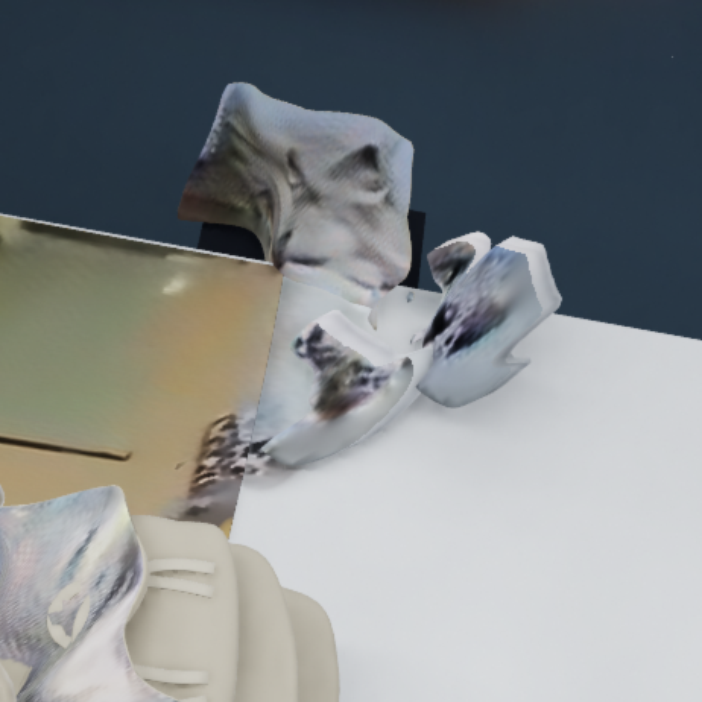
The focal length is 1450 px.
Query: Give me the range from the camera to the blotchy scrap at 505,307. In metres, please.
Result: I'd estimate 2.26 metres.
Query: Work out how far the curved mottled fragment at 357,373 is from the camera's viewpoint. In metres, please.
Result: The camera is 2.25 metres from the curved mottled fragment at 357,373.
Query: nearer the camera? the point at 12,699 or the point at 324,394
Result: The point at 12,699, it seems.
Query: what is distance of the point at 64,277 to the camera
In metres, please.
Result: The camera is 2.34 metres from the point at 64,277.
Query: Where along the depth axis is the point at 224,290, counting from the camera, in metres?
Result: Approximately 2.38 metres.
